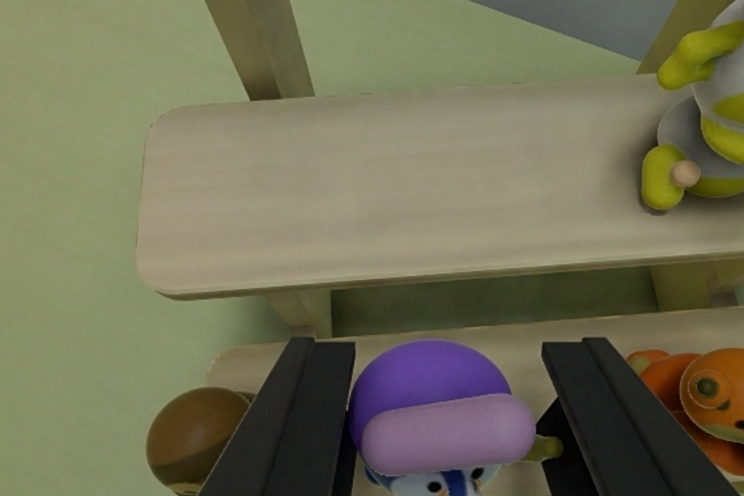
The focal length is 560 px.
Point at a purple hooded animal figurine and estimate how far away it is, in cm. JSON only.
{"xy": [430, 395], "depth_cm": 9.6}
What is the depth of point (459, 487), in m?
0.096
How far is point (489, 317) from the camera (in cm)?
22.8
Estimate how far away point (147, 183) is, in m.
0.140
